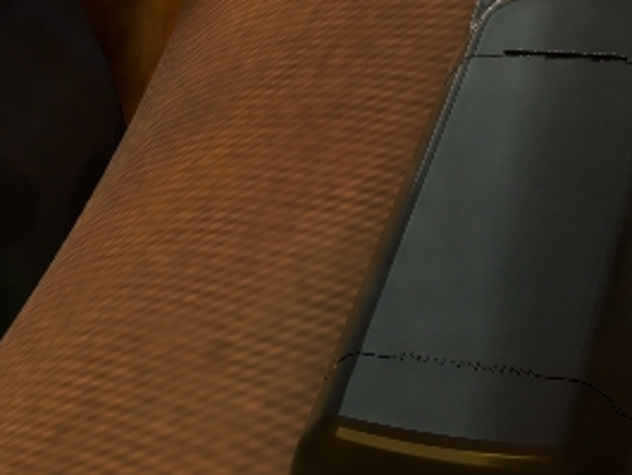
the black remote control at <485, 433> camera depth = 177 mm
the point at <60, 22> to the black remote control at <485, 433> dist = 230 mm
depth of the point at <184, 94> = 340 mm
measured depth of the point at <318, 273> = 246 mm
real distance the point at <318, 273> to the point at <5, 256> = 174 mm
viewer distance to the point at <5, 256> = 397 mm
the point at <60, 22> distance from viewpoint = 373 mm
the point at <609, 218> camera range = 197 mm
